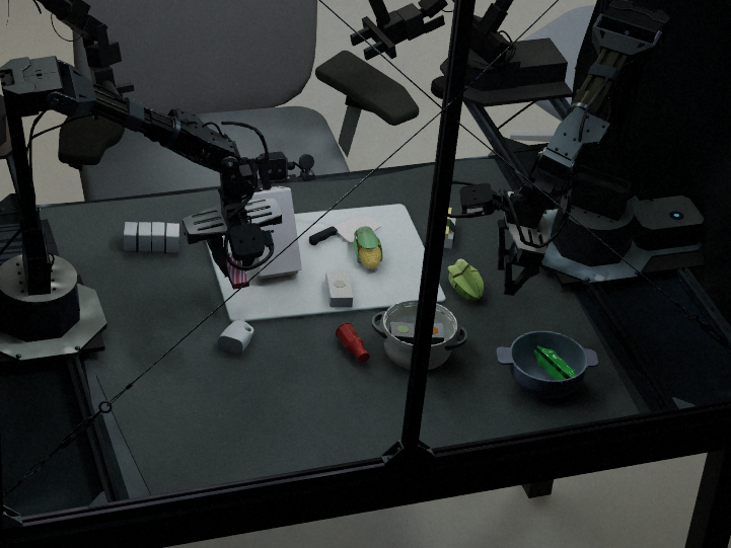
The spot at <457, 59> is at a depth of 250 centimeters.
The toy cleaver seen at <341, 229> is at a depth of 336 centimeters.
The spot at <642, 432> is at a depth of 303 centimeters.
The spot at <655, 397> is at a depth of 309 centimeters.
The spot at <297, 367> is at a depth of 309 centimeters.
